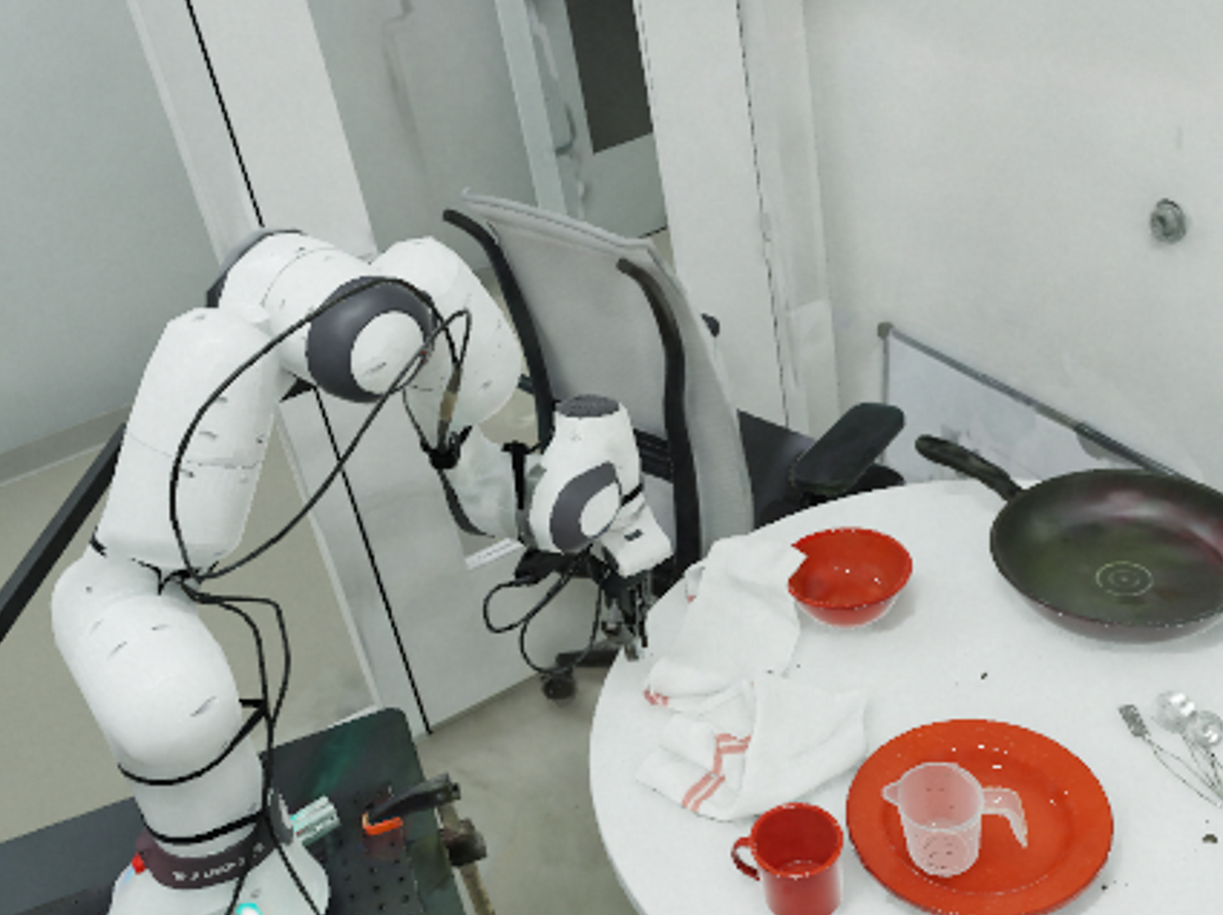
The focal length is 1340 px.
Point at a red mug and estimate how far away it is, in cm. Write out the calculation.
Location: (792, 861)
Edge pixels: (757, 818), (839, 901)
Size in pixels = √((839 − 757)² + (901 − 818)²) = 117 px
Actual size ≈ 11.1 cm
Depth = focal length × actual size ÷ size in pixels = 1340 × 11.1 ÷ 117 = 127.1 cm
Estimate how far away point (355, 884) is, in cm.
136.2
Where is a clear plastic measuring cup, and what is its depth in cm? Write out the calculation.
Location: (956, 804)
Edge pixels: (904, 833), (1009, 789)
Size in pixels = √((1009 − 904)² + (833 − 789)²) = 114 px
Actual size ≈ 10.9 cm
Depth = focal length × actual size ÷ size in pixels = 1340 × 10.9 ÷ 114 = 128.1 cm
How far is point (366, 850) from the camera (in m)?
1.398
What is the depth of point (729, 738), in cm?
149.7
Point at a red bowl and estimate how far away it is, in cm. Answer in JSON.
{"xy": [841, 562], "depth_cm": 174.7}
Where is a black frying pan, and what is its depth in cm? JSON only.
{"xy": [1140, 576], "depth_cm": 164.9}
